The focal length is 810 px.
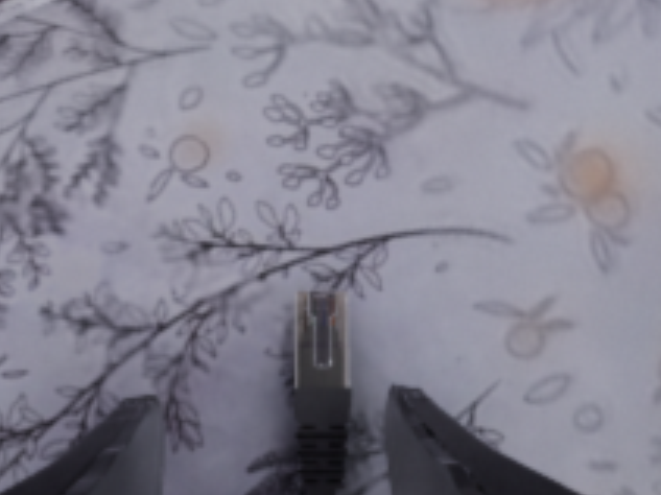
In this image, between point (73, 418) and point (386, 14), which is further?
point (386, 14)

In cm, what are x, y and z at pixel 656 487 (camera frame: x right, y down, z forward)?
(7.4, 5.5, 18.3)

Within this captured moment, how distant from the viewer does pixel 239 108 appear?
19.6 cm

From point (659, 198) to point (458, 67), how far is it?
0.185ft

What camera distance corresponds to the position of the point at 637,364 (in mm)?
188

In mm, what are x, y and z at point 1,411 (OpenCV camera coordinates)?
(-75, 38, 179)

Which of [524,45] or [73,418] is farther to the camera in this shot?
[524,45]

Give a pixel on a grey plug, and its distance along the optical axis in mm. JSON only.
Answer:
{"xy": [314, 368], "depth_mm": 176}

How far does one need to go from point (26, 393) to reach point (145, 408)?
0.065m

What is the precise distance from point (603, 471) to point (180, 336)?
0.102 metres

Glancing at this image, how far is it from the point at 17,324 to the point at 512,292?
4.53 inches

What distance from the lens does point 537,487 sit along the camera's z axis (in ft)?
0.295

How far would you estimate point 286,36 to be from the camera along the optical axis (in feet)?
0.658

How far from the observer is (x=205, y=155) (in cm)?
19.4

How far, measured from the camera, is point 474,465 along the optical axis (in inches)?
3.85

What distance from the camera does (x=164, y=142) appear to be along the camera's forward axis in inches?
7.63

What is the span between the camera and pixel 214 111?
7.72 inches
